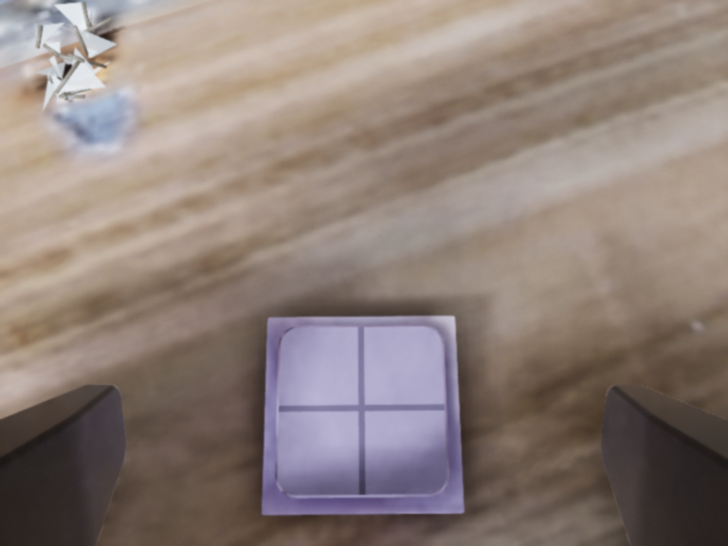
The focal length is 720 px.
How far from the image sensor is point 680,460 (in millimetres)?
73

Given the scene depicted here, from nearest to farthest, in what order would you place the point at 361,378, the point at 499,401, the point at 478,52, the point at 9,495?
the point at 9,495 < the point at 361,378 < the point at 499,401 < the point at 478,52

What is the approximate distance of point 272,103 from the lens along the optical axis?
0.504 ft

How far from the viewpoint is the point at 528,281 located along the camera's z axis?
14.2 cm

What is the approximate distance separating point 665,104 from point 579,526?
0.292ft

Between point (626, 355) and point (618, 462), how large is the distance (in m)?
0.053

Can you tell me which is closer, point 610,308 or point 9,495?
point 9,495

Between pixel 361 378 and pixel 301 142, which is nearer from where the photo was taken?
pixel 361 378

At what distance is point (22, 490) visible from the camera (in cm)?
6.9

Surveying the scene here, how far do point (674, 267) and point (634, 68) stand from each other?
0.045 metres

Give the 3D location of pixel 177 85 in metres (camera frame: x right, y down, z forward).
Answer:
(-0.040, -0.040, 0.155)

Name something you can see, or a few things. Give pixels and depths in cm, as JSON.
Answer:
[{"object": "purple toy building block", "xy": [345, 382], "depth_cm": 11.3}]

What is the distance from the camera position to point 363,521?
0.425 feet

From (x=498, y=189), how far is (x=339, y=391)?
0.059 m

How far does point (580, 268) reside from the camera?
14.3 cm

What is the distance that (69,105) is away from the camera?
154 mm

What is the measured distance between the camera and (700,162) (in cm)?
15.0

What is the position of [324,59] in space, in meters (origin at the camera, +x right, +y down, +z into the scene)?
(-0.009, -0.047, 0.157)
